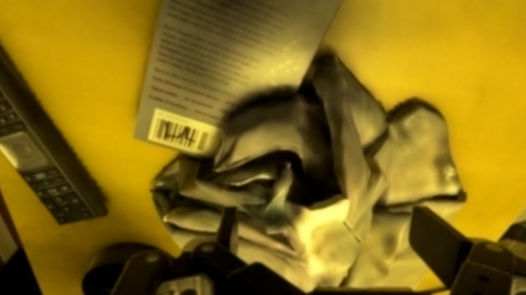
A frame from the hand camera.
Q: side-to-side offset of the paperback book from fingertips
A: Left by 0.044 metres.
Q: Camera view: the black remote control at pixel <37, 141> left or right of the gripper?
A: Left.
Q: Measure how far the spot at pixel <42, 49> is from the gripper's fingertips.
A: Roughly 0.241 metres.
